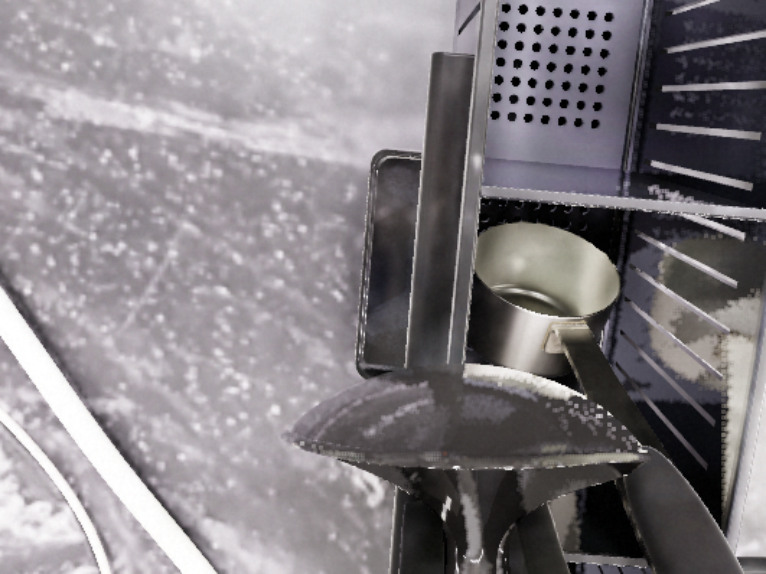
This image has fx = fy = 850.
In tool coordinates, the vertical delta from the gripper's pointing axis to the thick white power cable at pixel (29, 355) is 0.7 centimetres up.
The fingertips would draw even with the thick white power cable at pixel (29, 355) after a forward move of 10.3 centimetres.
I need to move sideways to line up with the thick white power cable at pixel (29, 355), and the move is 13.3 centimetres left.
